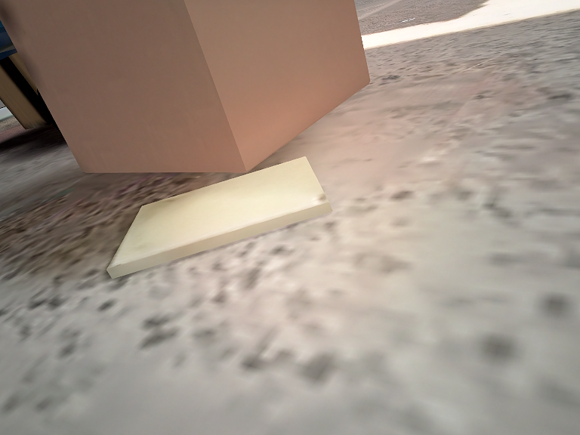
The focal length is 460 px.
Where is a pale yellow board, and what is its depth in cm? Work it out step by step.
Location: (297, 193)
Edge pixels: (120, 244), (319, 183)
Size in the image = √((319 − 120)² + (244 − 183)²) = 208 px
Physical size ≈ 11.3 cm
Distance = focal length × physical size / size in the image = 460 × 11.3 / 208 = 25.0 cm
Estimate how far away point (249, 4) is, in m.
0.313
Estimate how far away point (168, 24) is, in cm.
28.6
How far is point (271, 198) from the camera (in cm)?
25.1
